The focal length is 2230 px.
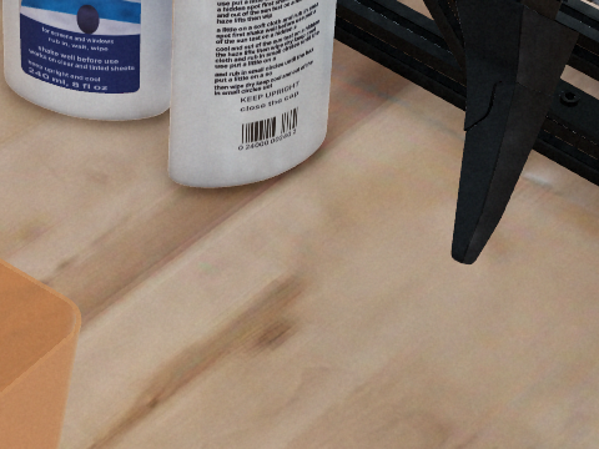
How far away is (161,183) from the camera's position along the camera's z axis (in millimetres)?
887

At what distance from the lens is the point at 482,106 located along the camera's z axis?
1.920 feet

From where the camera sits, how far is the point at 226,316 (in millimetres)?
834

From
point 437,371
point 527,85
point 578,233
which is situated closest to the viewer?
point 527,85

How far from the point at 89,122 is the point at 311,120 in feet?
0.310

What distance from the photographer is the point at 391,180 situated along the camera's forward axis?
89.7 centimetres

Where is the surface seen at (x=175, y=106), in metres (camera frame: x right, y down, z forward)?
(-0.048, -0.045, 0.859)

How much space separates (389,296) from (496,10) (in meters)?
0.289

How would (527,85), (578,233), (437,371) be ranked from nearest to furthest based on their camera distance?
(527,85) → (437,371) → (578,233)

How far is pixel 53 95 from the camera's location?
0.907 meters

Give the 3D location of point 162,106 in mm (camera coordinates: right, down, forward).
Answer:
(-56, -48, 914)

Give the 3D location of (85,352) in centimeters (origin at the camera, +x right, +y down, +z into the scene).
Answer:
(-7.8, 4.7, 81.6)

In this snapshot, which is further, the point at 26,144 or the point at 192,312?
the point at 26,144

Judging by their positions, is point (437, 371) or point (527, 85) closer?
point (527, 85)

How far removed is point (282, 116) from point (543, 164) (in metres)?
0.115

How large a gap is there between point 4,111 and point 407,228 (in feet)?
0.573

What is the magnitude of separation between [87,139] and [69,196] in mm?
36

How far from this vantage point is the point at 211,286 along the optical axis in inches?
33.29

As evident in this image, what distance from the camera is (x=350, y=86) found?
93.9 cm

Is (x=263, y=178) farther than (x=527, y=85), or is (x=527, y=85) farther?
(x=263, y=178)

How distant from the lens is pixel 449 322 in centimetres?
83.9

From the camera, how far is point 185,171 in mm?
878

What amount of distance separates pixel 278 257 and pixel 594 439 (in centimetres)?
14.4
